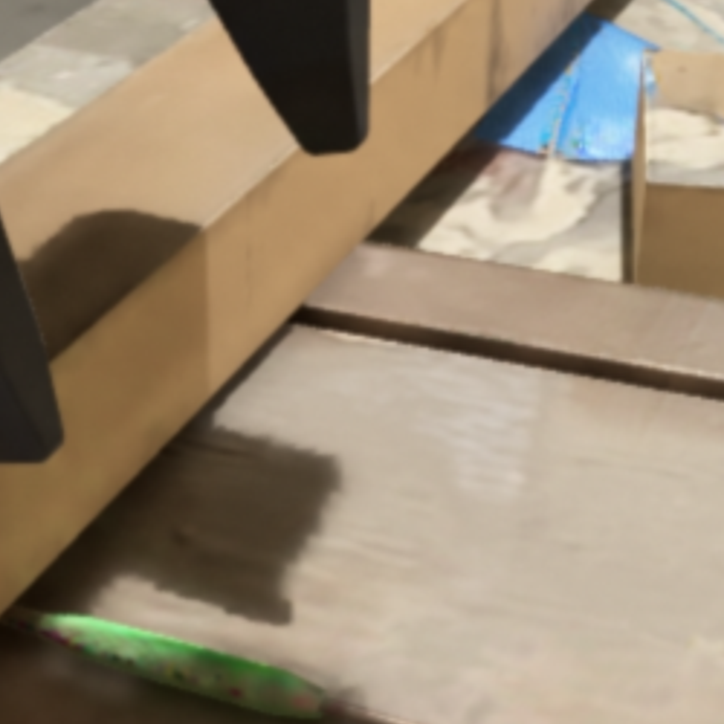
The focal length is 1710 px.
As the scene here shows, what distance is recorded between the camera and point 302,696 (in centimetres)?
30.7

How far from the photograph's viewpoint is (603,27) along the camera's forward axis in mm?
595

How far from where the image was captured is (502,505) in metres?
0.36

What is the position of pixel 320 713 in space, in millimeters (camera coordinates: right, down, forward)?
(-7, 62, 309)

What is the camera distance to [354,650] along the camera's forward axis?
1.066 feet

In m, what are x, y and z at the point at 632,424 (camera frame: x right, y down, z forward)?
(0.060, 0.014, 0.380)

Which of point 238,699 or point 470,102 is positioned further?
point 470,102

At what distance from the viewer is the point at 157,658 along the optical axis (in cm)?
31.5

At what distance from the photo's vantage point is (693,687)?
0.32 meters

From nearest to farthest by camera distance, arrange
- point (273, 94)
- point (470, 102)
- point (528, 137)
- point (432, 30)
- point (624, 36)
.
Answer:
point (273, 94)
point (432, 30)
point (470, 102)
point (528, 137)
point (624, 36)

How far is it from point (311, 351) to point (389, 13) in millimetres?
103

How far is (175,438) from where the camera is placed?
1.237 ft

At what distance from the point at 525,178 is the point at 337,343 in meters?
0.13

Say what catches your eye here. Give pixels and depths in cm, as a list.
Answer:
- brown wooden board [502,314]: 40.9 cm
- short wooden block [713,195]: 43.5 cm

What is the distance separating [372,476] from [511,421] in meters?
0.04

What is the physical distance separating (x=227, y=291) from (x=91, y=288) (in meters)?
0.04

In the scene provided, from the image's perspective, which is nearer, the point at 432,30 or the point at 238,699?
the point at 238,699

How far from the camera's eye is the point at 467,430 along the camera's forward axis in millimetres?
379
